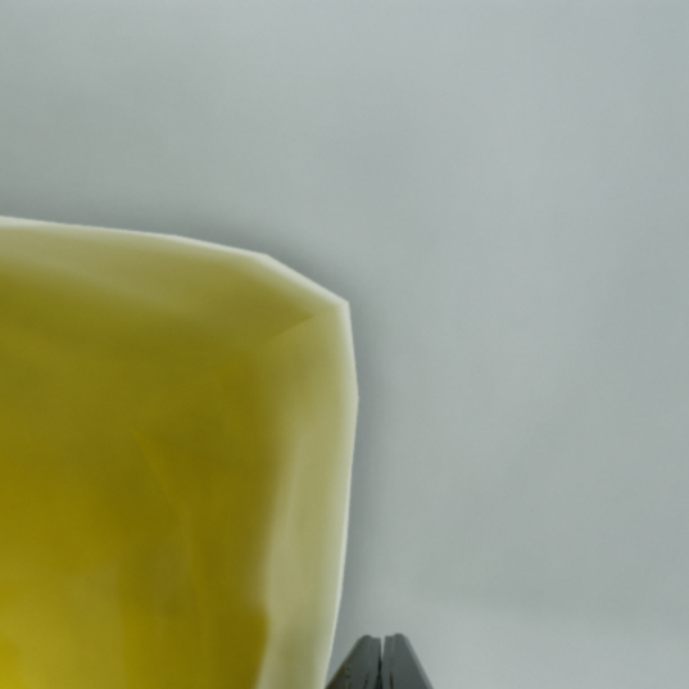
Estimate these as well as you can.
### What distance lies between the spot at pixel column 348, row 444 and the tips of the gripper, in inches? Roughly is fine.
1 in

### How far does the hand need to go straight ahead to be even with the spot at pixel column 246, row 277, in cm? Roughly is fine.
2 cm

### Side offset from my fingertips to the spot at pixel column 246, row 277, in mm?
17 mm left

